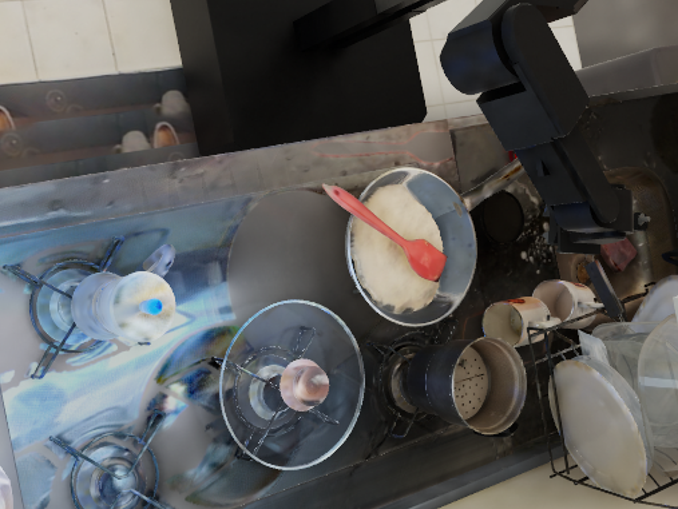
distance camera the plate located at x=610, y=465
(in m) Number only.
1.4
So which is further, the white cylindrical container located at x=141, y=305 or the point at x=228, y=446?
point at x=228, y=446
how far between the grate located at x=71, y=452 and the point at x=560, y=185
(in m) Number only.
0.7
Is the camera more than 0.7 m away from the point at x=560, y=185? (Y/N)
Y
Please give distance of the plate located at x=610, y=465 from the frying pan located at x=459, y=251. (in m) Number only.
0.4
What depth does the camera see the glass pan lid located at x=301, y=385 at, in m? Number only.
1.4
